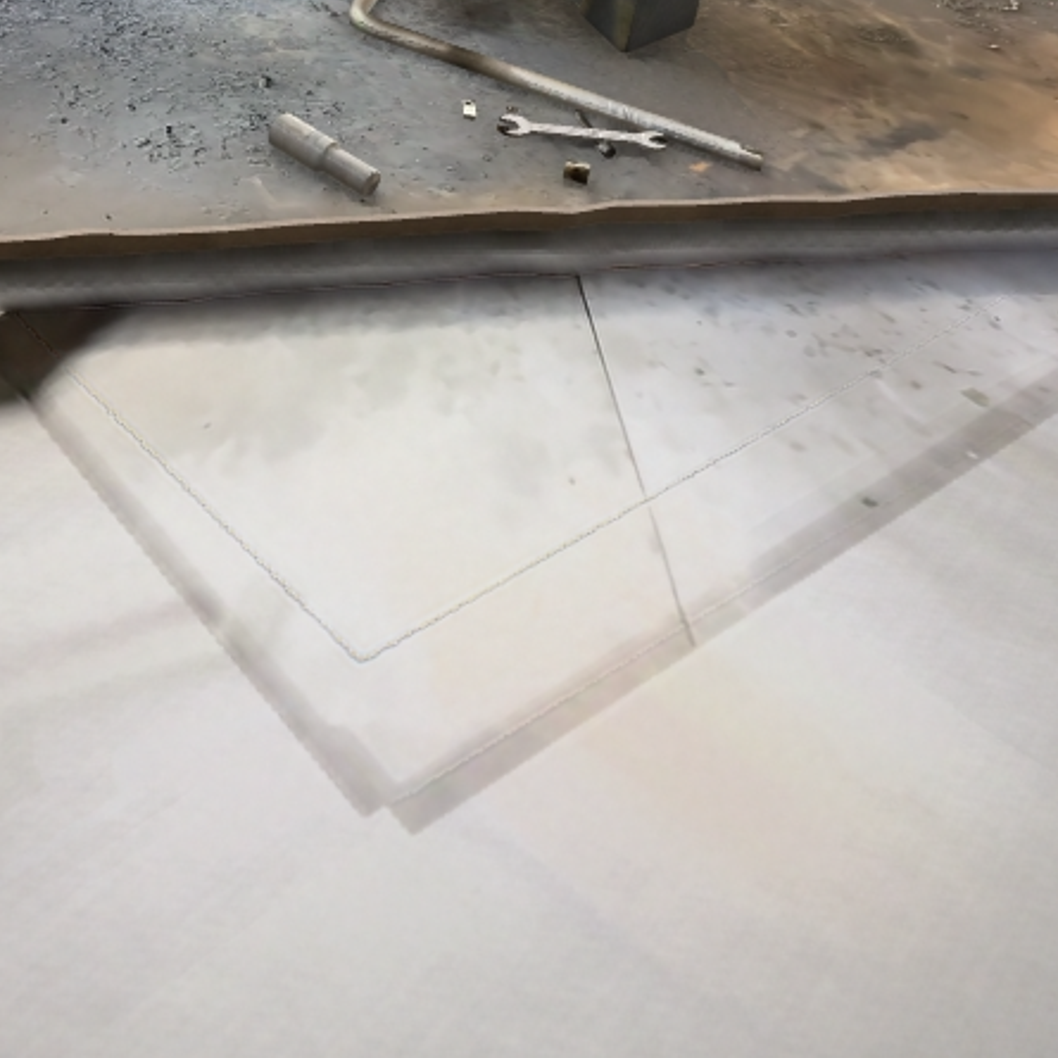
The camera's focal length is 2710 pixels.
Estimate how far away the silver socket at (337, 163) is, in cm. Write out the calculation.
True size ≈ 7.9 cm
Edge pixels: (271, 124), (377, 187)
Size in the image = √((377 - 271)² + (187 - 124)²) = 123 px
Depth = focal length · true size / size in the image = 2710 · 7.9 / 123 = 174.1 cm
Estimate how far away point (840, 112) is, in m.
1.880
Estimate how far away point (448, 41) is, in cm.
184.1
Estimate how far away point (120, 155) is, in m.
1.630
